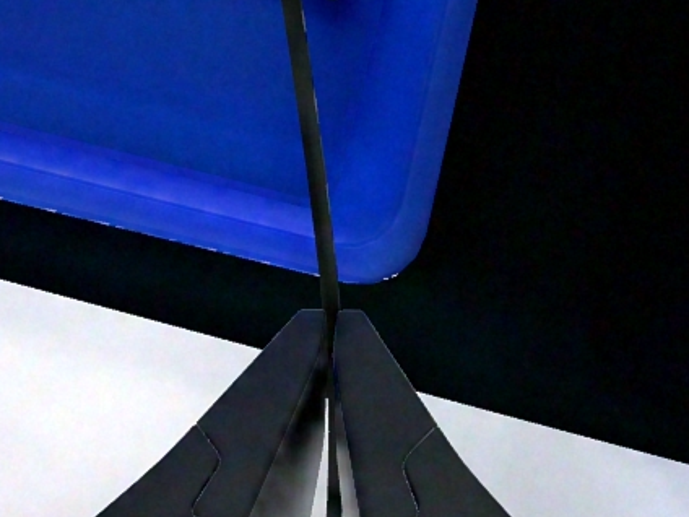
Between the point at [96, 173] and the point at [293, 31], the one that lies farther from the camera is the point at [96, 173].
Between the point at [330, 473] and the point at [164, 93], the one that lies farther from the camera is the point at [164, 93].
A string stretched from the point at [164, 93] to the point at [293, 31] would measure 84 millimetres.
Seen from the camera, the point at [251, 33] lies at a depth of 191 millimetres.
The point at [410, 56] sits 176 millimetres from the camera.
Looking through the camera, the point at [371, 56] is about 193 millimetres away.
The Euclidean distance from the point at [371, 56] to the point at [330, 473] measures 112 millimetres.
